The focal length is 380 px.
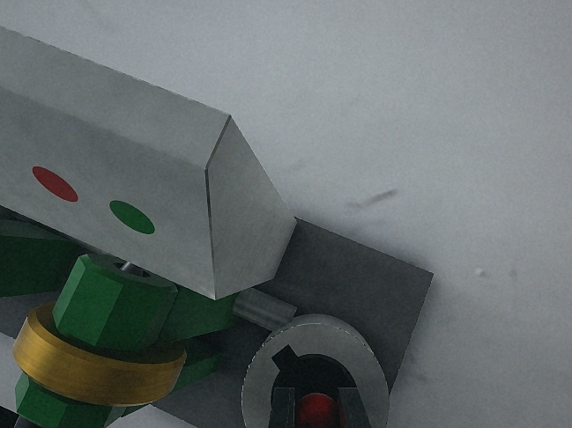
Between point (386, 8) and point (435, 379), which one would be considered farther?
point (386, 8)

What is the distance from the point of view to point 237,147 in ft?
0.19

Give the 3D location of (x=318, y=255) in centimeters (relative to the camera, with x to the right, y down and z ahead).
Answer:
(1.6, 2.0, 18.5)

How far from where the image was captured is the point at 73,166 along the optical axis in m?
0.06

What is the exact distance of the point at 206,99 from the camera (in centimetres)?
21.2

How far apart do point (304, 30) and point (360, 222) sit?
11.2 centimetres

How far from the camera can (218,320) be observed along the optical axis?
0.16 meters

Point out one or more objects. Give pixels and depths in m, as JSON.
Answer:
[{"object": "red rounded knob", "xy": [315, 406], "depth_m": 0.122}, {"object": "gold disc", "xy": [156, 365], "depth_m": 0.110}]

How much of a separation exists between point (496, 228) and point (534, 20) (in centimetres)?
11.7

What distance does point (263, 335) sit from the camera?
7.20 inches

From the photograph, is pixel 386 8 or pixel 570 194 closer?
pixel 570 194

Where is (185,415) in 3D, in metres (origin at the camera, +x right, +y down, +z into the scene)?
(-0.047, 0.094, 0.182)

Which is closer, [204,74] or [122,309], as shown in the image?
[122,309]

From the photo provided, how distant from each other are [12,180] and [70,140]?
31mm

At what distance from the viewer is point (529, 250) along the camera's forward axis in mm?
186

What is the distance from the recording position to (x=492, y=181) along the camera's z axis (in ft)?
0.63

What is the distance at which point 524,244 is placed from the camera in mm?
187

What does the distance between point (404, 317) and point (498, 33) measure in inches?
6.33
